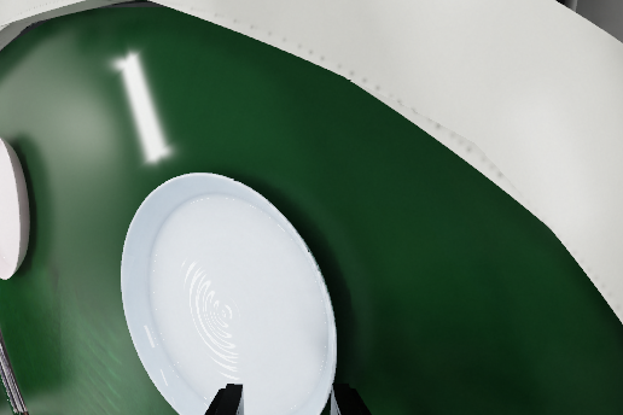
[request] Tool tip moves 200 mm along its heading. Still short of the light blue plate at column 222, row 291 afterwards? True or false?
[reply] False
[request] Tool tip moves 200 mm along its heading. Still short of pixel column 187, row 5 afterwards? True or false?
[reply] False
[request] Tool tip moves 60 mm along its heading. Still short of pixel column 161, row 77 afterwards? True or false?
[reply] True
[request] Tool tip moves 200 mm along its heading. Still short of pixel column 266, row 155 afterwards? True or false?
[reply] False
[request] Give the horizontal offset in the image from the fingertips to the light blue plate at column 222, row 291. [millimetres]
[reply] Probably 39 mm left.
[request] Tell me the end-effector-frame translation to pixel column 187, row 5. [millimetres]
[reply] Move 54 mm left, 189 mm up and 69 mm forward.
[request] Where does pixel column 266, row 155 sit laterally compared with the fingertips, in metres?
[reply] 0.011 m left, more or less.
